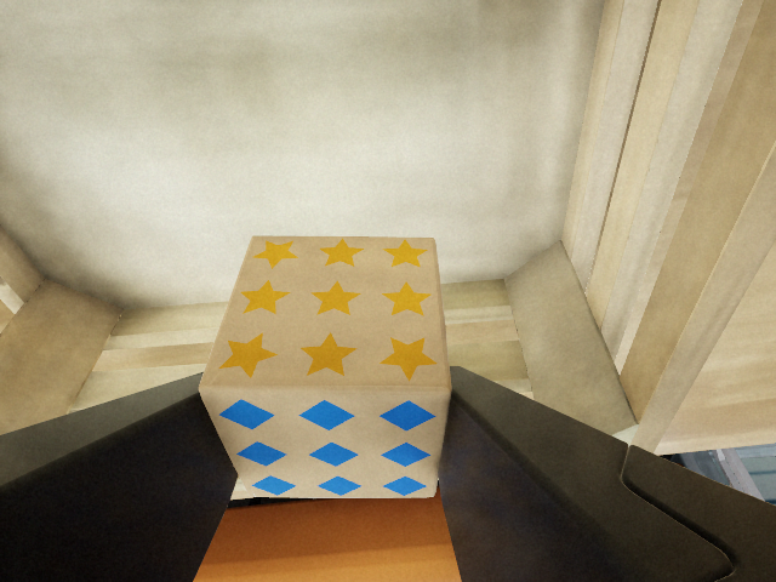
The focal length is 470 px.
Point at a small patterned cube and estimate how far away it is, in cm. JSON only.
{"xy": [312, 392], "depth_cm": 5.3}
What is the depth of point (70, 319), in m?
0.134
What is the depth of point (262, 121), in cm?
10.4
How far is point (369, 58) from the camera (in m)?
0.095
